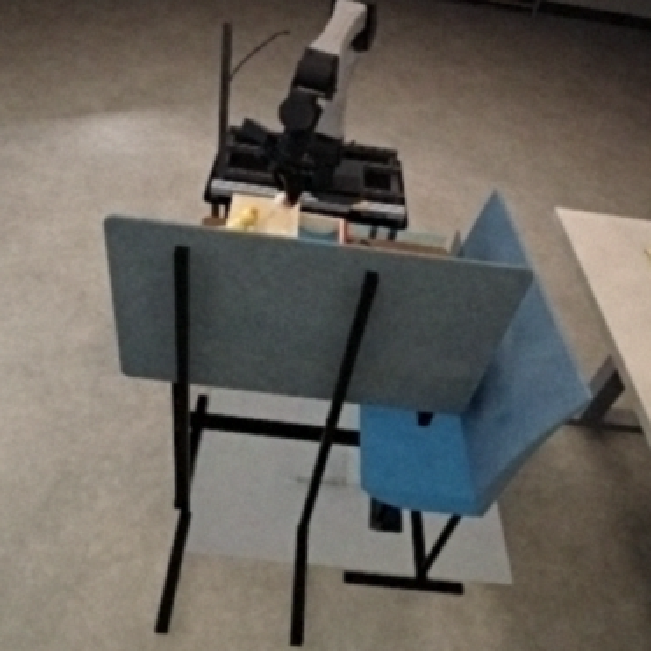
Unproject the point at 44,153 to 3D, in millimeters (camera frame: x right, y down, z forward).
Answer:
(-1253, -770, 2627)

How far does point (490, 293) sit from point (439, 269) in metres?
0.105

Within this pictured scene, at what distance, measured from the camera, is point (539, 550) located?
1.680 meters

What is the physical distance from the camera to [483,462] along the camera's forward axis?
1207 mm

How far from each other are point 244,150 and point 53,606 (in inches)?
47.82

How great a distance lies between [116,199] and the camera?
2.476m

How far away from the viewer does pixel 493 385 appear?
122.8cm

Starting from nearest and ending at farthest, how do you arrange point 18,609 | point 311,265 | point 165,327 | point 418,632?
point 311,265 < point 165,327 < point 18,609 < point 418,632

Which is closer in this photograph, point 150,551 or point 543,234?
point 150,551

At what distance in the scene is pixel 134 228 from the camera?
93.0cm

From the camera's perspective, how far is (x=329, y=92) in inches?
44.02

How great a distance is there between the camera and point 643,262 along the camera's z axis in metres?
1.441

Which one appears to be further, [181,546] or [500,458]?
[181,546]

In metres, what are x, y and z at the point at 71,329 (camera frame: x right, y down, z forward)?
(-0.835, 0.009, 1.958)

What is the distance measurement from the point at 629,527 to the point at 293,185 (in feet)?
4.566

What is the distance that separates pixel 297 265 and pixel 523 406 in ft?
1.625

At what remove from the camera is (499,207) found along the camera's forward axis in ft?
4.490
